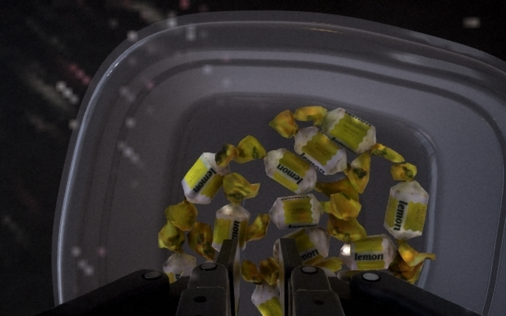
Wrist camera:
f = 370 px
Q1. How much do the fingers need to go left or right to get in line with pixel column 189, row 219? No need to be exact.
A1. 3 centimeters left, roughly.

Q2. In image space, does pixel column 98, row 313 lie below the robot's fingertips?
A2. Yes.

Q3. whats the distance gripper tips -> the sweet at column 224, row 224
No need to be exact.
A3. Close to 2 centimeters.

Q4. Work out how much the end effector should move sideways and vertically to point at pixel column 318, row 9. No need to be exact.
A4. Slide 3 centimeters right and 11 centimeters up.

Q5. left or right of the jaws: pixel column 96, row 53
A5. left

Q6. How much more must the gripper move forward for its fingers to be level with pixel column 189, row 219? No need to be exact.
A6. Still 1 centimeter.

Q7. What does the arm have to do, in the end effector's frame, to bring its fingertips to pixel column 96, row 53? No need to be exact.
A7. It's 8 centimeters left, 10 centimeters up and 3 centimeters forward.

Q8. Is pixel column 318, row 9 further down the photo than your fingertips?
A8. No.

